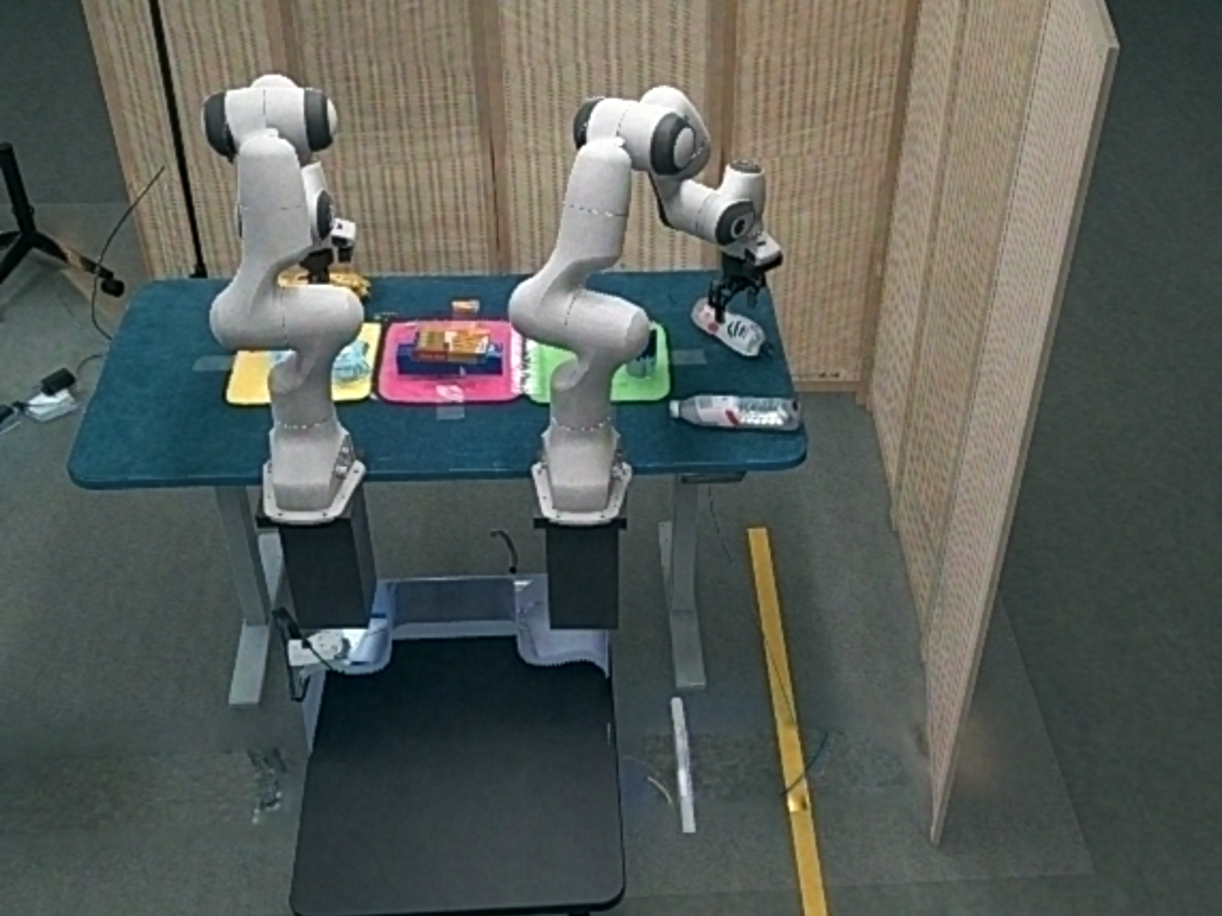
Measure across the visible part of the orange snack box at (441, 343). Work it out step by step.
Actual size ≈ 15.8 cm
Edge pixels: (411, 342), (489, 346)
Size in the image = √((489 - 411)² + (346 - 342)²) = 78 px
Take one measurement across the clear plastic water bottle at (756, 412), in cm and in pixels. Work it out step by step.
Actual size ≈ 23.9 cm
Edge pixels: (678, 409), (799, 415)
Size in the image = √((799 - 678)² + (415 - 409)²) = 121 px
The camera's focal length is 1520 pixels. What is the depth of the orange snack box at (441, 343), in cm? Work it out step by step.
Depth = focal length · actual size / size in the image = 1520 · 15.8 / 78 = 307.9 cm
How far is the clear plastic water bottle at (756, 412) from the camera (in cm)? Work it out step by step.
Depth = focal length · actual size / size in the image = 1520 · 23.9 / 121 = 300.2 cm
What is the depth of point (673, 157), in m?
2.538
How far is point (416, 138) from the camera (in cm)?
365.4
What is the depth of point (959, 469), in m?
3.158
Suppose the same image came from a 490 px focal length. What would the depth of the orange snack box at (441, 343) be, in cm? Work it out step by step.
Depth = focal length · actual size / size in the image = 490 · 15.8 / 78 = 99.3 cm
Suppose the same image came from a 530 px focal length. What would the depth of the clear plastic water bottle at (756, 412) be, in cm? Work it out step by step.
Depth = focal length · actual size / size in the image = 530 · 23.9 / 121 = 104.7 cm
